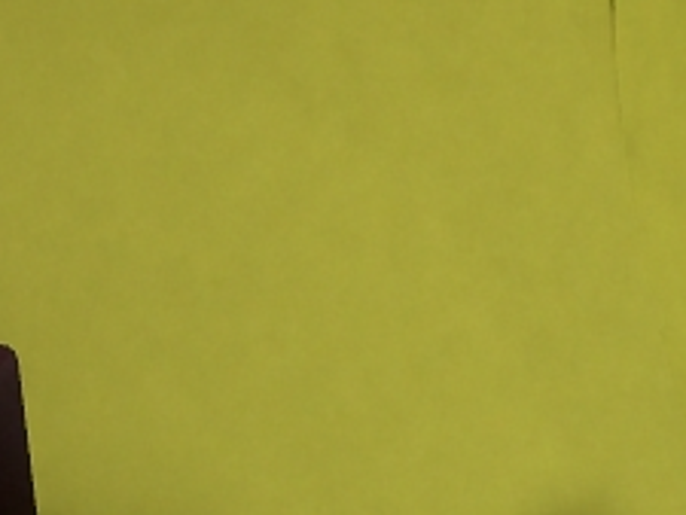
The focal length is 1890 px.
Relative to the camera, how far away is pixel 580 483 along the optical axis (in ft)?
0.508

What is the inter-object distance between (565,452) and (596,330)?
0.011m

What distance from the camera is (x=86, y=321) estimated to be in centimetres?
14.8

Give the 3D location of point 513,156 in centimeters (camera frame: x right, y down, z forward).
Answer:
(1.4, -0.8, 15.9)

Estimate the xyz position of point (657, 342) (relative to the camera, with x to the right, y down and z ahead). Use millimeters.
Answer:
(27, 7, 159)

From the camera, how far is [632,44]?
162mm

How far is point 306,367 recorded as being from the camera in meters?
0.151

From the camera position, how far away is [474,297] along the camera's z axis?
0.156 meters

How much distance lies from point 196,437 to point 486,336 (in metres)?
0.025

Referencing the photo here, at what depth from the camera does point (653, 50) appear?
0.534ft

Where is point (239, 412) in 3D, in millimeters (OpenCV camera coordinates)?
(-8, 12, 150)

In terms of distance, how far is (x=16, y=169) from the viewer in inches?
5.87

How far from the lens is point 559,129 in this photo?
0.160 meters

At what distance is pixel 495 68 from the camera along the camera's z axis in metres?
0.159
